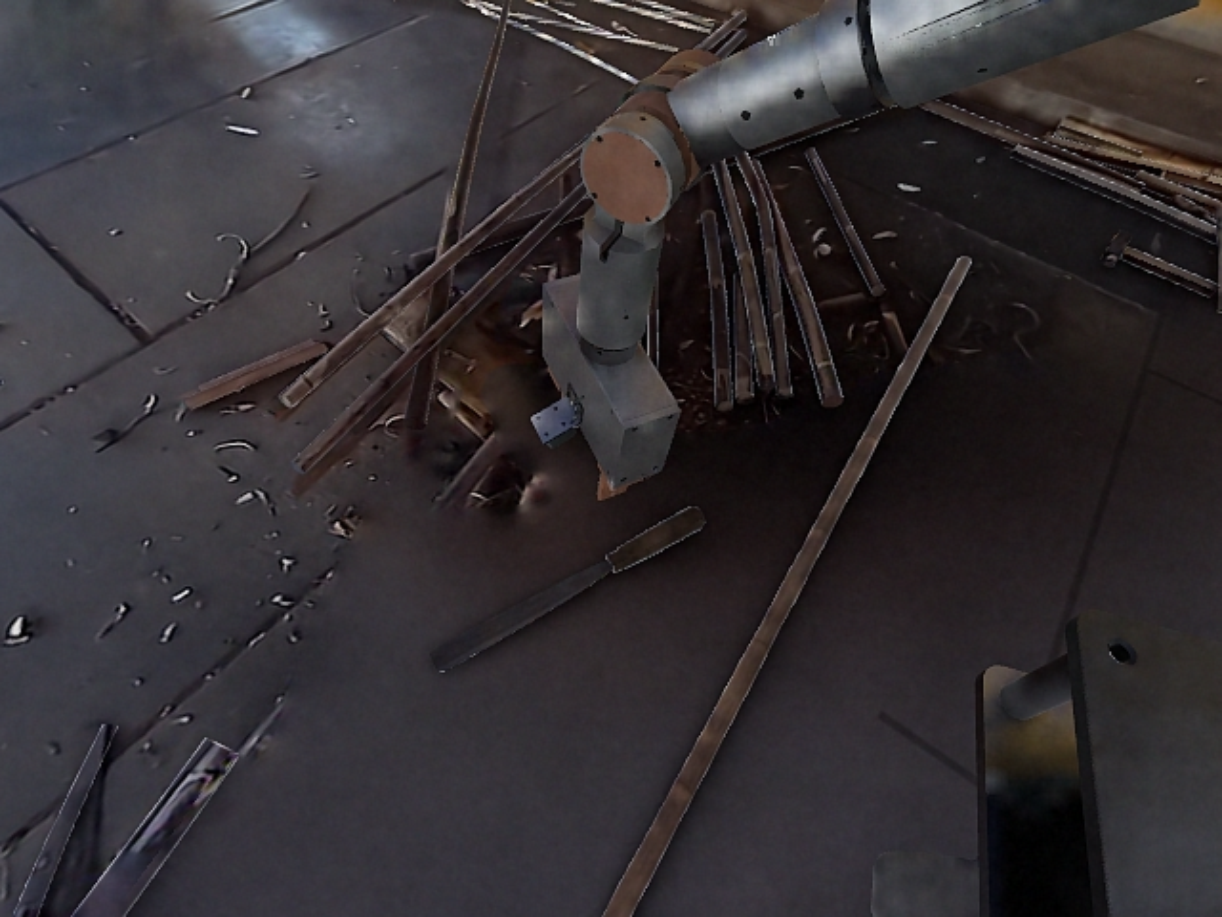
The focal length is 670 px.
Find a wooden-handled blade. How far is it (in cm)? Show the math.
Position in the image: (442, 661)
Edges: (433, 663), (702, 513)
Size in pixels = sqrt((702 - 433)^2 + (663 - 513)^2) = 308 px
Physical size ≈ 32.6 cm
Distance = focal length * physical size / size in pixels = 670 * 32.6 / 308 = 70.9 cm
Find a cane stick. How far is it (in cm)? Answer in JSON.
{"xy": [631, 879], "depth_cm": 56.3}
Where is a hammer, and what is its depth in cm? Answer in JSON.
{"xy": [1121, 245], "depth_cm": 105.5}
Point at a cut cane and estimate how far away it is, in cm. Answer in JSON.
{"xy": [860, 260], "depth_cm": 102.9}
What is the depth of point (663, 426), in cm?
46.2
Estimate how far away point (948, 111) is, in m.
1.282
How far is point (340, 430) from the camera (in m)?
0.755
